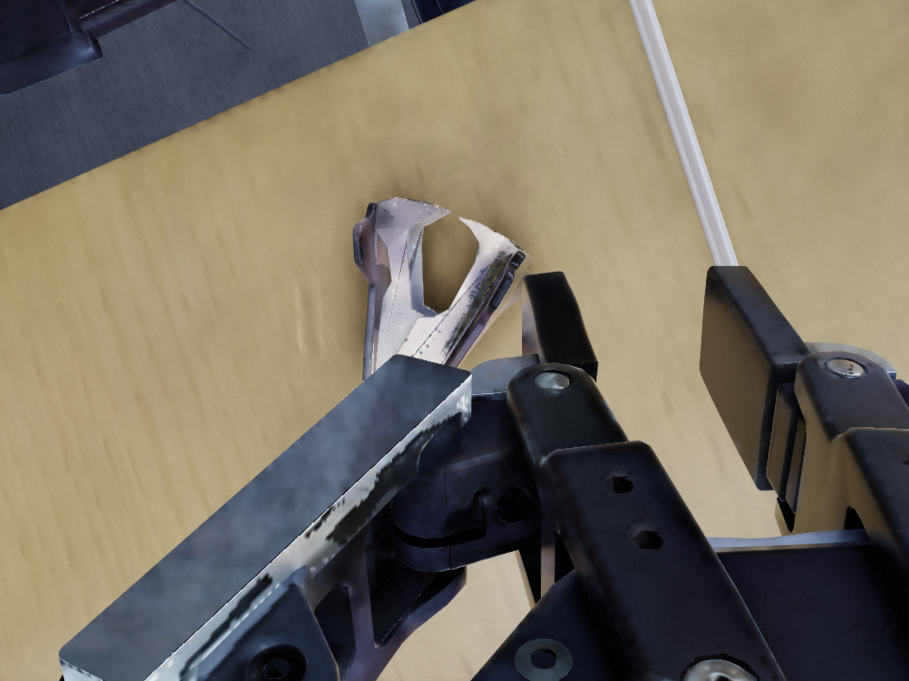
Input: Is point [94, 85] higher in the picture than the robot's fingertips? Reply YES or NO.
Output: YES
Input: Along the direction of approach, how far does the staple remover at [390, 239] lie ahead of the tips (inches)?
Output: 3.2
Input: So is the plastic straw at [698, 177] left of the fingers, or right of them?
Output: right
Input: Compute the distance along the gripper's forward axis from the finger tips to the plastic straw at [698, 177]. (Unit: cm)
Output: 9.4
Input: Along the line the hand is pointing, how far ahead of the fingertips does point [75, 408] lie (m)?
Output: 0.095
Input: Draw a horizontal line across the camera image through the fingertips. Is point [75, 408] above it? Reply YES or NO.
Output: NO
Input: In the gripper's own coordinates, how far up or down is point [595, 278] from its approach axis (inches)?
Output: down by 1.2
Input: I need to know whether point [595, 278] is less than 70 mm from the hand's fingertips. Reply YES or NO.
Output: NO
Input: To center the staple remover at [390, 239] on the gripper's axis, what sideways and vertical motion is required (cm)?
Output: left by 4.8, then down by 1.4
